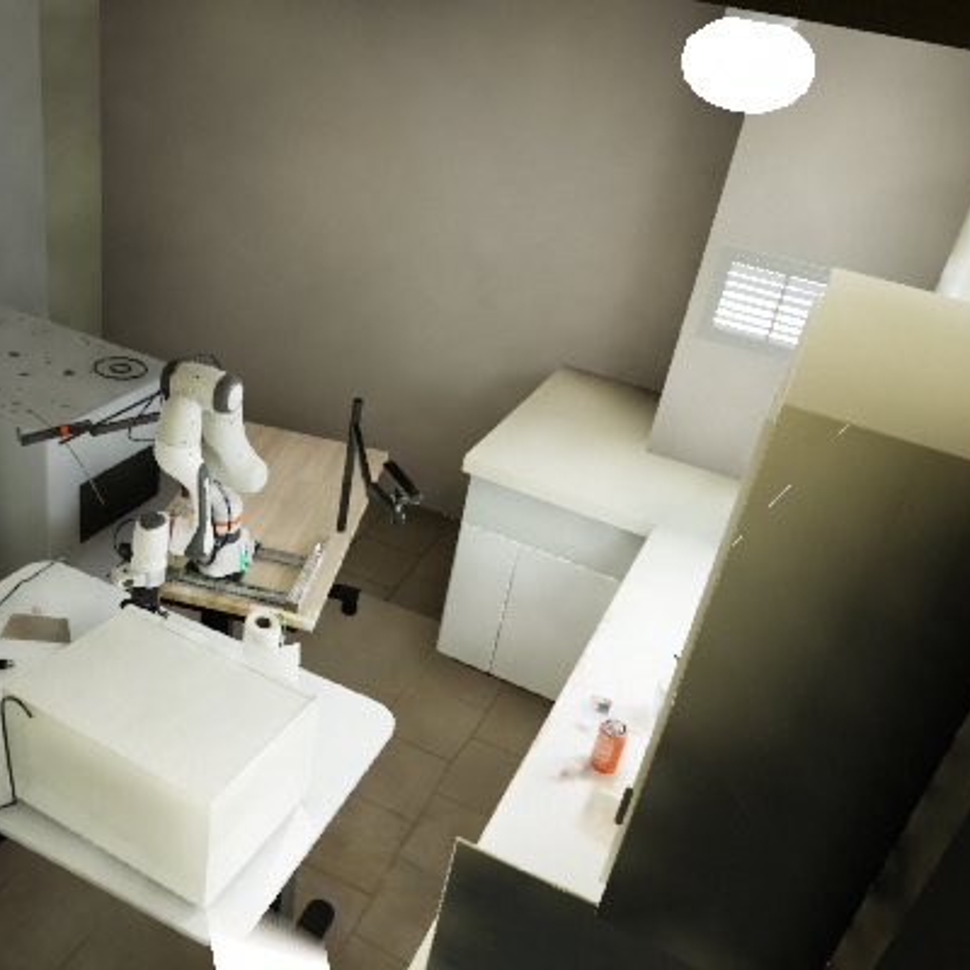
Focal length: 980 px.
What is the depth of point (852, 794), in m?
1.190
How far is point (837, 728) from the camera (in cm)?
116.5
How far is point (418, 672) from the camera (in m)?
3.868
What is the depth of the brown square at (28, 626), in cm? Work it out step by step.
Actual size: about 17.0 cm
Opposite edges: (4, 625), (70, 630)
Size in the image = sqrt((70 - 4)^2 + (630 - 625)^2) = 66 px
Distance = focal length * actual size / size in the image = 980 * 17.0 / 66 = 252.4 cm
